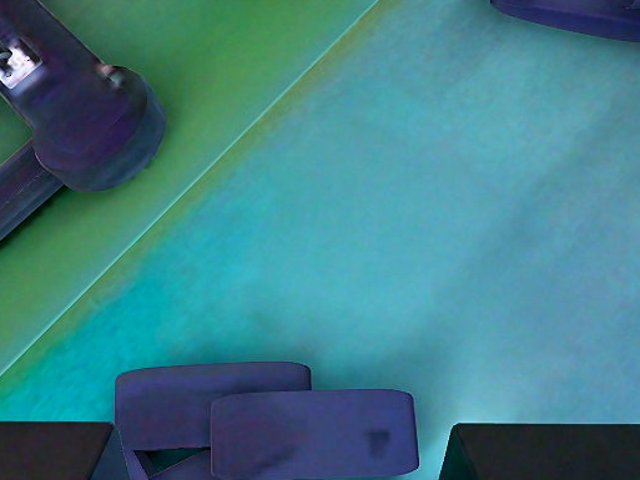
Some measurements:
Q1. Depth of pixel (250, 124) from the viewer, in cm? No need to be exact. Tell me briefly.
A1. Pixel (250, 124) lies at roughly 27 cm from the camera.

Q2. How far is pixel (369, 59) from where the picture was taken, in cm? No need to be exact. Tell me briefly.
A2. Pixel (369, 59) appears at a camera distance of 27 cm.

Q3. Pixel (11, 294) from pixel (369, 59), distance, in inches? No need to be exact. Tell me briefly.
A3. As the crow flies, pixel (11, 294) to pixel (369, 59) is 7 in.

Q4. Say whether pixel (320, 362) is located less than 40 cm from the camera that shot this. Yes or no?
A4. Yes.

